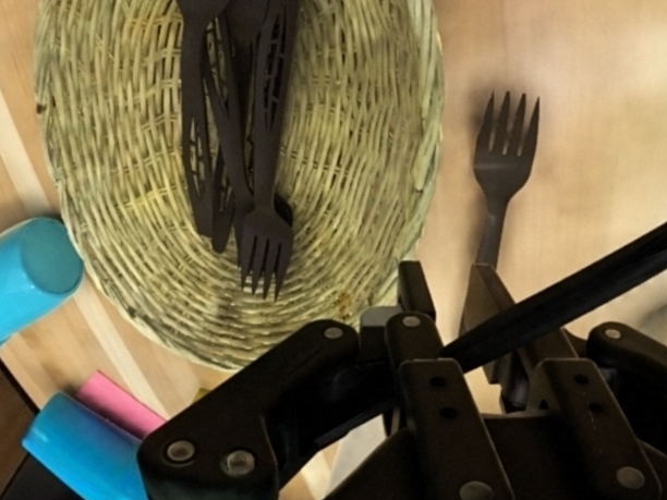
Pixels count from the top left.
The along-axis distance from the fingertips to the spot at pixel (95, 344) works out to 7 inches.
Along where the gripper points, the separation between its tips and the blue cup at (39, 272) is 4 inches.
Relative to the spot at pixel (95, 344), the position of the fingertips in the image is higher.
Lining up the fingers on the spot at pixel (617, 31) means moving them 3 inches to the right and 3 inches up.
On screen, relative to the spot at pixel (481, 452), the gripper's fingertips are higher.
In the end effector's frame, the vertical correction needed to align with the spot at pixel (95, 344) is 5 inches down.
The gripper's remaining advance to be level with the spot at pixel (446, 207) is 3 inches.
